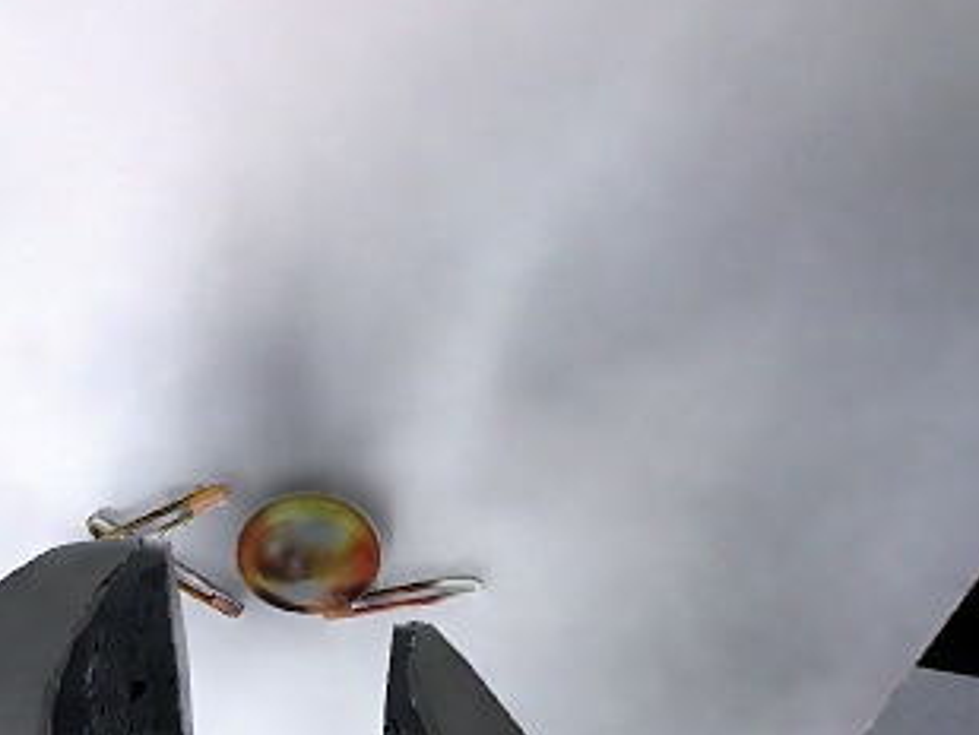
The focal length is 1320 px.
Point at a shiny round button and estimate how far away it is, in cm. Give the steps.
Pixel: (315, 575)
Edges: (235, 552), (380, 552)
Apparent size = 380 - 235 = 145 px
Physical size: about 1.9 cm
Depth = focal length * physical size / apparent size = 1320 * 1.9 / 145 = 17.3 cm
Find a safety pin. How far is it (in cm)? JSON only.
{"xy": [198, 508], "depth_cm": 17.5}
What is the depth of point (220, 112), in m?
0.15
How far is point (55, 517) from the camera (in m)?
0.18
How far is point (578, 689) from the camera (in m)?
0.20
